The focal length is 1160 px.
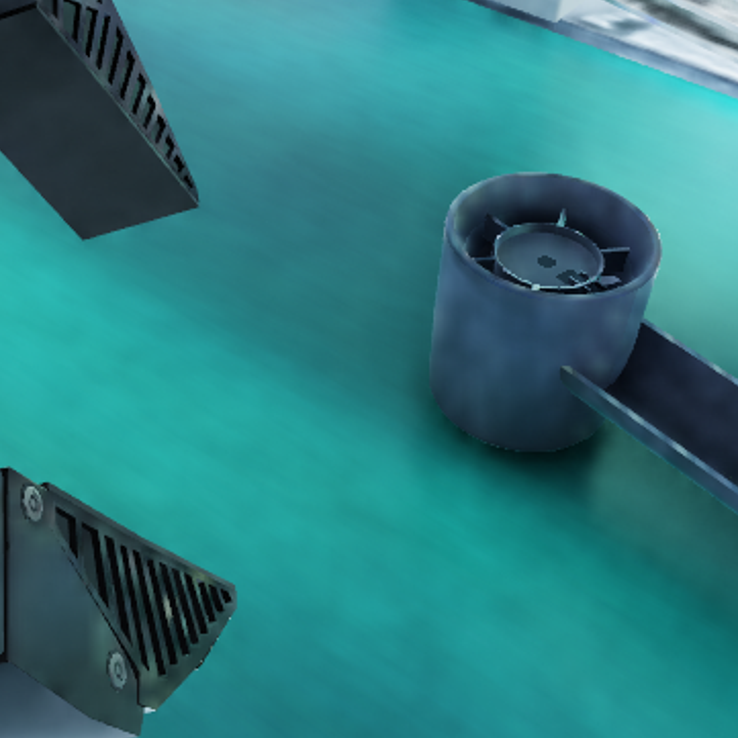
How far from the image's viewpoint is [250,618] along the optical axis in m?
0.303

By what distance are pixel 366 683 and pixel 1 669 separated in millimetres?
171

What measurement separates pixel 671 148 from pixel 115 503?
0.952 ft

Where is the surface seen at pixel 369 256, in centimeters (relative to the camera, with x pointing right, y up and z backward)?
(0.0, 4.1, -42.3)

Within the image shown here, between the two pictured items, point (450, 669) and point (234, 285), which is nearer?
point (450, 669)

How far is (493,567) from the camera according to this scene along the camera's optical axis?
12.68 inches

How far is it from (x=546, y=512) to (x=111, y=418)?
133 mm

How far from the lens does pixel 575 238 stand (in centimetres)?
34.8

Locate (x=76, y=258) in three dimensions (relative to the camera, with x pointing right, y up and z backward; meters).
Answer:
(-0.104, 0.039, -0.410)

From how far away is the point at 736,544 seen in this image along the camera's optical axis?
0.335m

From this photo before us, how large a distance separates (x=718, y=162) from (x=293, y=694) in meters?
0.307

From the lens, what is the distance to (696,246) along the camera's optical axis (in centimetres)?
44.2

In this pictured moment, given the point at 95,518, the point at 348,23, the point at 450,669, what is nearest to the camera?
the point at 95,518

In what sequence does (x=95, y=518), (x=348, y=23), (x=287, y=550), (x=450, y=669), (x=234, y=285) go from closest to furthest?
1. (x=95, y=518)
2. (x=450, y=669)
3. (x=287, y=550)
4. (x=234, y=285)
5. (x=348, y=23)

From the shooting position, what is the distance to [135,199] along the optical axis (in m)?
0.236

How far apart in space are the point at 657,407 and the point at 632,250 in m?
0.046

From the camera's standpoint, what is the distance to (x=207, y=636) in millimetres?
189

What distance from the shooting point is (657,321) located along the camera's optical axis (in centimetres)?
40.7

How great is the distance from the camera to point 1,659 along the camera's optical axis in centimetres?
13.1

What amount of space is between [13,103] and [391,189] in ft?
0.863

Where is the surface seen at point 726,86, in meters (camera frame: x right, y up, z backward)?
(0.161, 0.127, -0.530)
